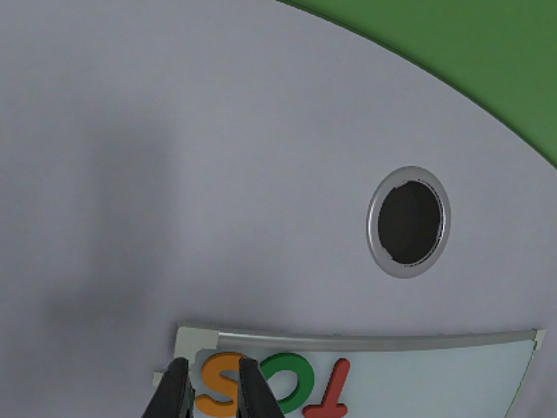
[request] Which sits further from the lens, point [439, 372] or point [303, 349]?
[reply] point [439, 372]
[request] Does point [433, 400] fall at a range of less than 12 cm from the camera? (yes/no)
[reply] no
[request] Is point [178, 377] more distant from the camera than 5 cm? (yes/no)
[reply] yes
[request] Can you tell how far point [444, 348] is from the camera?
[reply] about 21.4 cm
[request] Tell me how far it is between point [178, 377] and point [224, 362].
[reply] about 9.8 cm
[request] Camera distance of point [224, 362]?
[reply] about 16.6 cm
[request] At what distance from the camera does point [279, 360] appear?
[reply] about 17.4 cm
